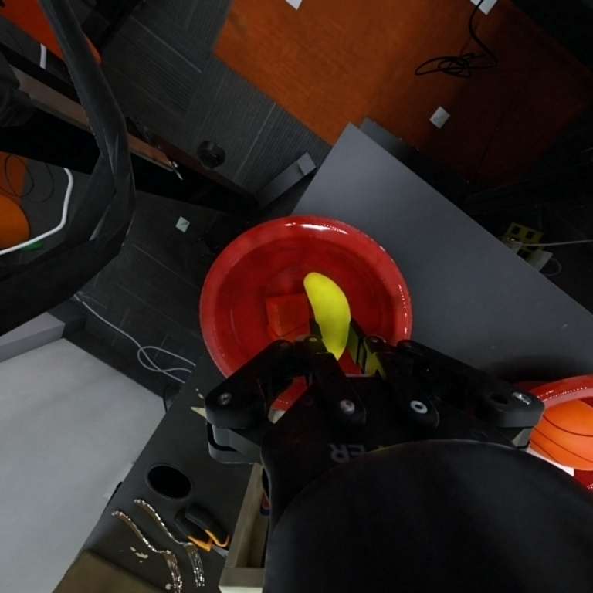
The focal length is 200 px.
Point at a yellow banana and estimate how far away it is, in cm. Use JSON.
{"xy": [330, 320], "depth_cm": 15.0}
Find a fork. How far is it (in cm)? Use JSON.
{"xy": [190, 546], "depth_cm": 36.1}
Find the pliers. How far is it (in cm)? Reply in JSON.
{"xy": [197, 527], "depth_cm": 33.7}
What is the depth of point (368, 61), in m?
0.714
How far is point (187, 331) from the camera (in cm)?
111.3
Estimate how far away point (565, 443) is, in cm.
16.8
